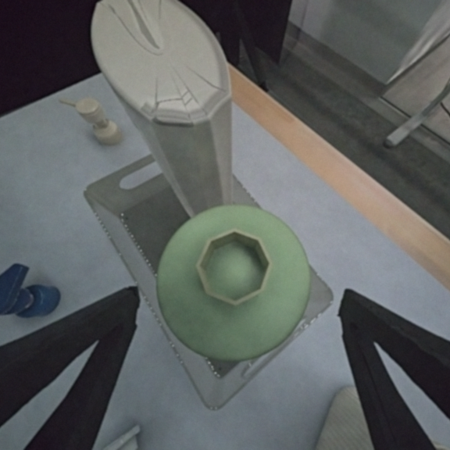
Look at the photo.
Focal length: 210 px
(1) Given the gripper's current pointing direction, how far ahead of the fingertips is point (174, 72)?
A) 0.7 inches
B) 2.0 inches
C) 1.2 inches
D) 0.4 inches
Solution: B
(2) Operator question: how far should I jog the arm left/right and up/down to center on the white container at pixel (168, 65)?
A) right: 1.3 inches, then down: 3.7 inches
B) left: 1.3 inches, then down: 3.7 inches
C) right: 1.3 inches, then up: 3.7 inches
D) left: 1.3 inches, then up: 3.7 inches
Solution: D
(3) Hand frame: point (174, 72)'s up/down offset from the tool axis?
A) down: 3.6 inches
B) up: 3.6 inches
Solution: B
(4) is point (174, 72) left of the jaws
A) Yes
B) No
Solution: A
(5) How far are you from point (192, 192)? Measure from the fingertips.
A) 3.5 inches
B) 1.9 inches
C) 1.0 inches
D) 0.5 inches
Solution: A
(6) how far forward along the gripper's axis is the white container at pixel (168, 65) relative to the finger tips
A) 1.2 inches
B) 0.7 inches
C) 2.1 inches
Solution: C
